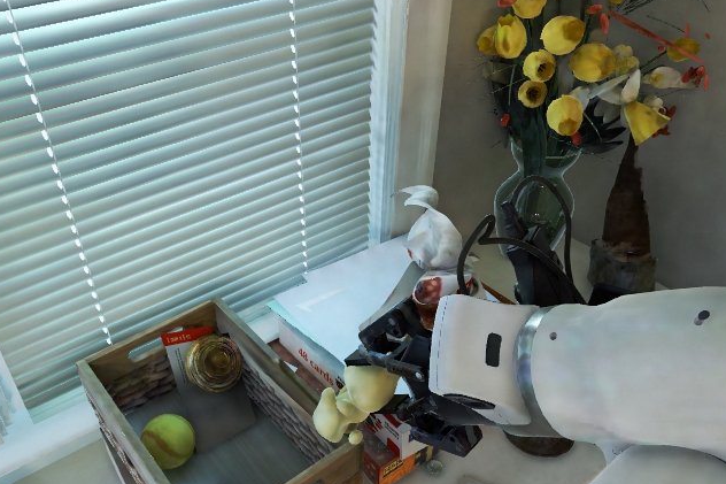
farther one between the pale yellow toy animal and the brown ornament ... the brown ornament
the carded pack seen at x=213, y=398 measured width ... 81 mm
the carded pack seen at x=213, y=398 longest dimension ... 141 mm
the carded pack seen at x=213, y=398 camera range ... 809 mm
